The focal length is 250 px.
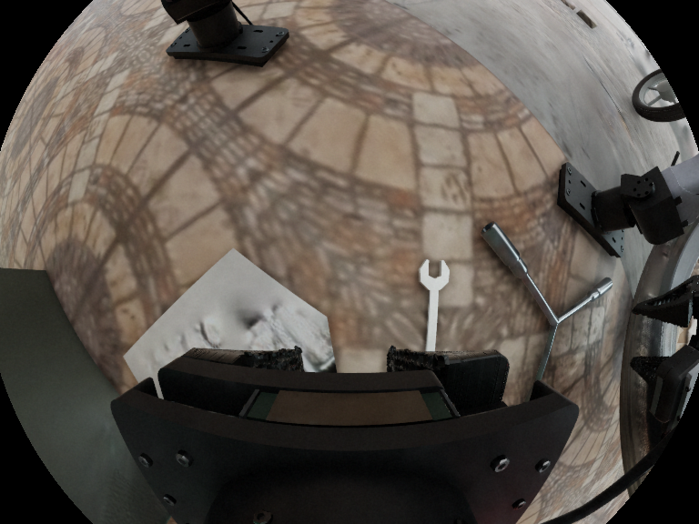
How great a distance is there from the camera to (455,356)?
0.198ft

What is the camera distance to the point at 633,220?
183 mm

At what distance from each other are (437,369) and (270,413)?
0.148 feet

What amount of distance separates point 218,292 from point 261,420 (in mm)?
221

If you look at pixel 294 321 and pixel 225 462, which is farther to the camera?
pixel 294 321

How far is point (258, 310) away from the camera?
0.749 ft

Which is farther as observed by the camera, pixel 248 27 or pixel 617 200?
pixel 248 27

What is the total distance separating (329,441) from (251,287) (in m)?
0.216

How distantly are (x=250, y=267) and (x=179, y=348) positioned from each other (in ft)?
0.414

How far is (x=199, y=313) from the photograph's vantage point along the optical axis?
22.4 centimetres

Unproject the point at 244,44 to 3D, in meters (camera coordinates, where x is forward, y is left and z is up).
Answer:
(0.224, 0.138, 0.287)

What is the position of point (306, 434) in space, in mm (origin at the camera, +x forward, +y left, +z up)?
(34, 7, -28)

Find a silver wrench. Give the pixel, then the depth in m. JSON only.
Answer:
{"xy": [433, 286], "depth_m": 0.237}

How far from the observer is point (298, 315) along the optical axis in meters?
0.231

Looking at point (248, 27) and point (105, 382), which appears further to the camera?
point (248, 27)

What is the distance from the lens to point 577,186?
245 millimetres

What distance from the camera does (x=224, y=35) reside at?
0.204 metres

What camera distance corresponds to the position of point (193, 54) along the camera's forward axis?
0.734 ft
